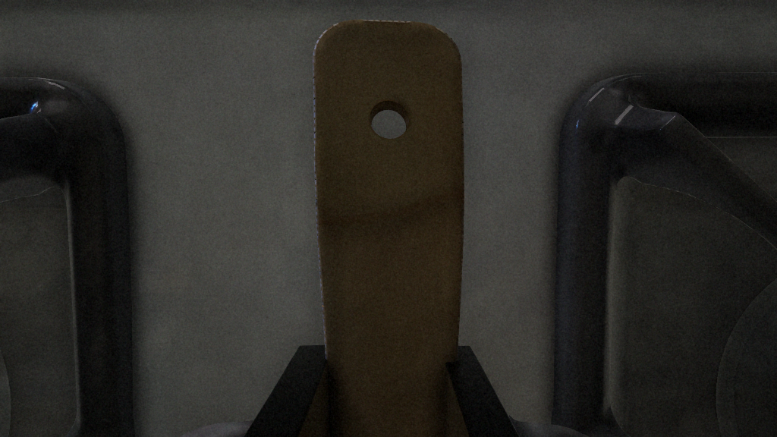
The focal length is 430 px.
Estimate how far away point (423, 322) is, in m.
0.08
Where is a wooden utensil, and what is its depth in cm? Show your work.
Pixel: (364, 69)
Edge pixels: (316, 229), (463, 227)
Apparent size = sqrt((463 - 316)**2 + (229 - 227)**2) = 147 px
Actual size ~ 2.7 cm
Distance = focal length * actual size / apparent size = 430 * 2.7 / 147 = 7.9 cm
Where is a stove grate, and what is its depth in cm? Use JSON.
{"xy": [80, 158], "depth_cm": 12.8}
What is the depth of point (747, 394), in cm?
17.0
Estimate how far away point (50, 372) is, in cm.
17.0
